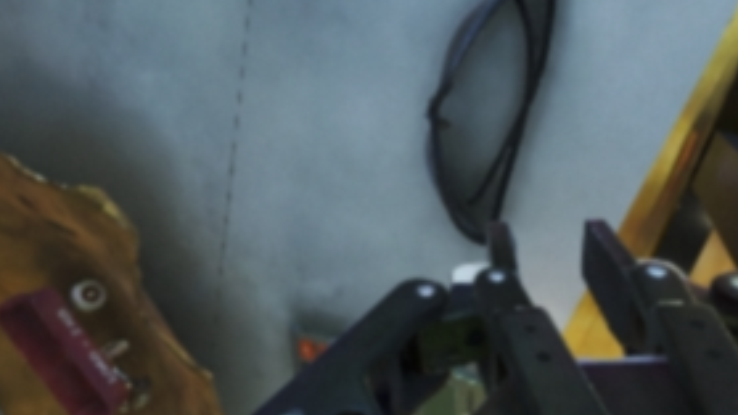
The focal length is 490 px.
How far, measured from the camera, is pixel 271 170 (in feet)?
1.02

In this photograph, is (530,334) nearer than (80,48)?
Yes

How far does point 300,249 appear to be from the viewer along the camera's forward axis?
32.4cm

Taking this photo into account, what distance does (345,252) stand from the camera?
31.0cm

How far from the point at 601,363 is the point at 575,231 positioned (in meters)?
0.17

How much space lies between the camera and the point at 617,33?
20.5 centimetres

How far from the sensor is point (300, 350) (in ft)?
1.10

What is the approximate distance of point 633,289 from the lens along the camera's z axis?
112mm

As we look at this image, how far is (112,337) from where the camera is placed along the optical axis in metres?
0.42

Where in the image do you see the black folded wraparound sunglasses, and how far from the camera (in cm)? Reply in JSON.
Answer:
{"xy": [437, 175], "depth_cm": 22.2}

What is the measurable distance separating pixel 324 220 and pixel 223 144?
7.5 cm

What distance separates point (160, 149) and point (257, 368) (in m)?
0.17

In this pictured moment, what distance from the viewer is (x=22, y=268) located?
413 mm

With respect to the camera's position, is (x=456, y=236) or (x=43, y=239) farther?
(x=43, y=239)

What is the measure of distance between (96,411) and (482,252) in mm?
312

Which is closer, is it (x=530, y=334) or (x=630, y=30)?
(x=530, y=334)

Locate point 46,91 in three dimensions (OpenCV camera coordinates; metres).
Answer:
(-0.197, -0.073, 0.362)

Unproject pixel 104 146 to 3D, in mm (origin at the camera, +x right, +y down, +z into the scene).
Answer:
(-164, -38, 359)
